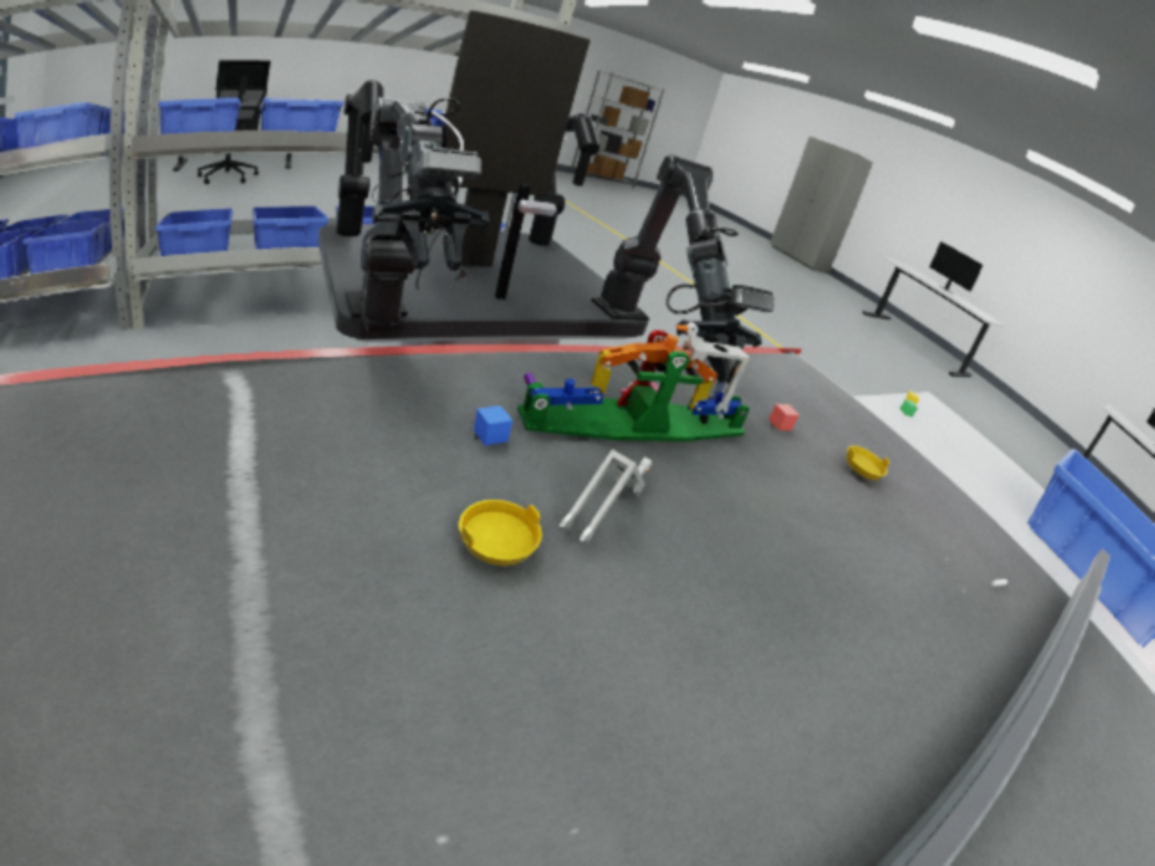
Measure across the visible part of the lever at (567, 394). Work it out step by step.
Physical size ≈ 10.3 cm
Opposite edges: (530, 394), (602, 394)
Apparent size = 602 - 530 = 72 px
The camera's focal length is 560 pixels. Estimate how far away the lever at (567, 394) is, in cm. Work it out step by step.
Depth = focal length × physical size / apparent size = 560 × 10.3 / 72 = 80.1 cm
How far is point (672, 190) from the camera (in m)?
1.095
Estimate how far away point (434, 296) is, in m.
1.152
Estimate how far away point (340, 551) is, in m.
0.514
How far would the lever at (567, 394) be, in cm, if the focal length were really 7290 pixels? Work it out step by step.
Depth = focal length × physical size / apparent size = 7290 × 10.3 / 72 = 1042.9 cm
